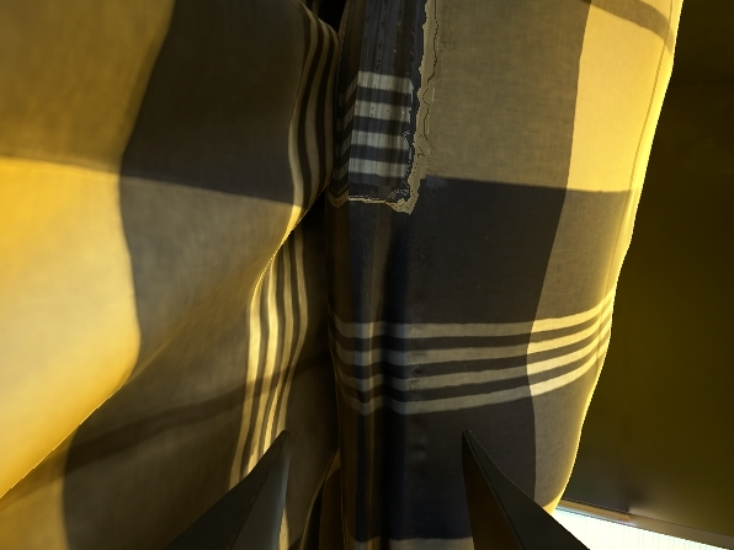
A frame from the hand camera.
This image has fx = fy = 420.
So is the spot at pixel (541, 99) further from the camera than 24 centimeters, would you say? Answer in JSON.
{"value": false}

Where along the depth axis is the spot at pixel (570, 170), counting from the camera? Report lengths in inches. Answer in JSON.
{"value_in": 6.8}

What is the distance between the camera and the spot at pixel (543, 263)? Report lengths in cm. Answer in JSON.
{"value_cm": 18.2}

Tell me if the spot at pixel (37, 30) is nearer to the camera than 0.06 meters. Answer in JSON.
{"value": false}

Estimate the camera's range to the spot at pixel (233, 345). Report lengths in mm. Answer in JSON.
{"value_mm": 146}

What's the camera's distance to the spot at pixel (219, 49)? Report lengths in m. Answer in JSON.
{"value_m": 0.118}

